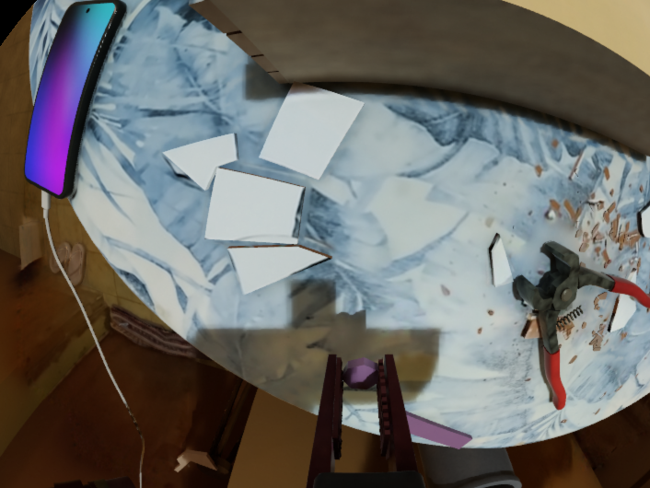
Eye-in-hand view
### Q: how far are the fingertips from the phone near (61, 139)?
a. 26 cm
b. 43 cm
a

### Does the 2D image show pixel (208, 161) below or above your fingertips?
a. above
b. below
a

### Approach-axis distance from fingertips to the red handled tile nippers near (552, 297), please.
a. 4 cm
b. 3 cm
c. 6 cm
a

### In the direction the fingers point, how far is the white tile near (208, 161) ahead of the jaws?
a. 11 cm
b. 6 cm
b

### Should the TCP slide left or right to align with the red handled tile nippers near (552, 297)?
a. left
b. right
b

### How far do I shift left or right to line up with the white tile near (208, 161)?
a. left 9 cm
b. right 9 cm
a

